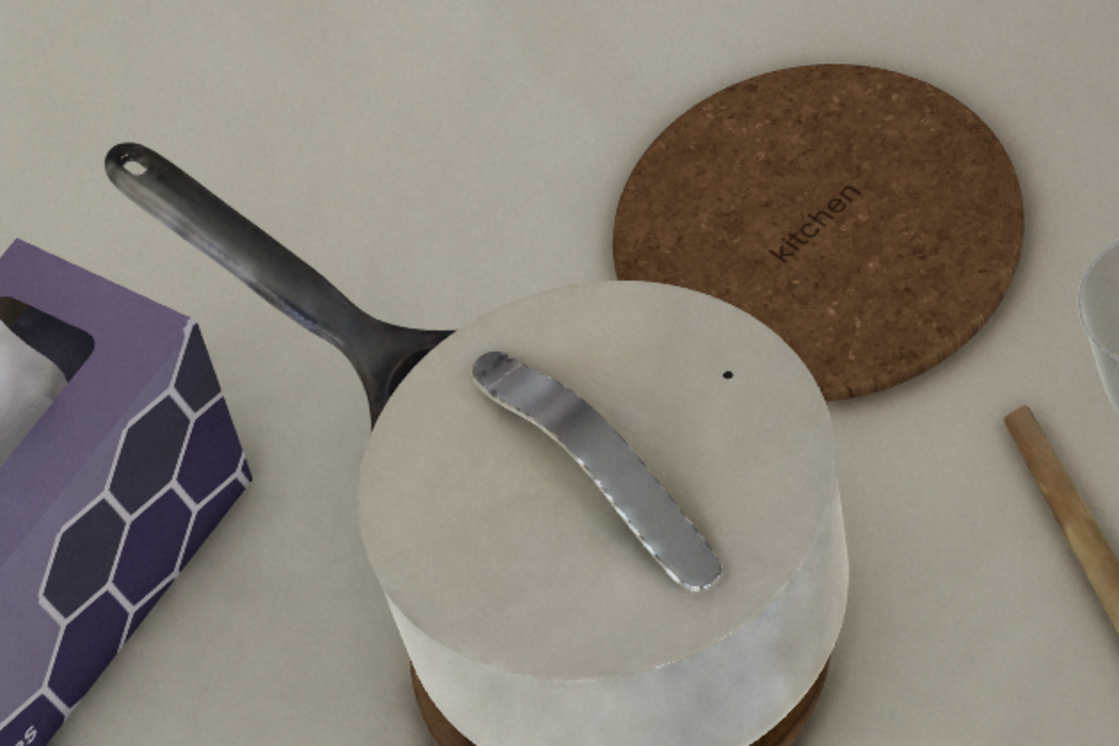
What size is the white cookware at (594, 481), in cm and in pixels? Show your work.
True size ≈ 20.3 cm
Opposite edges: (362, 539), (831, 422)
Apparent size = √((831 - 362)² + (539 - 422)²) = 483 px
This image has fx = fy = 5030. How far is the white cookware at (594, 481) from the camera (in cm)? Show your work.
Depth = focal length · true size / apparent size = 5030 · 20.3 / 483 = 211.4 cm
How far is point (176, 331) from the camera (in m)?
2.198
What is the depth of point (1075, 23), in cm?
237.2
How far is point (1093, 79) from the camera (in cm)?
235.1
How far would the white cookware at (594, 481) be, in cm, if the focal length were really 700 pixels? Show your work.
Depth = focal length · true size / apparent size = 700 · 20.3 / 483 = 29.4 cm
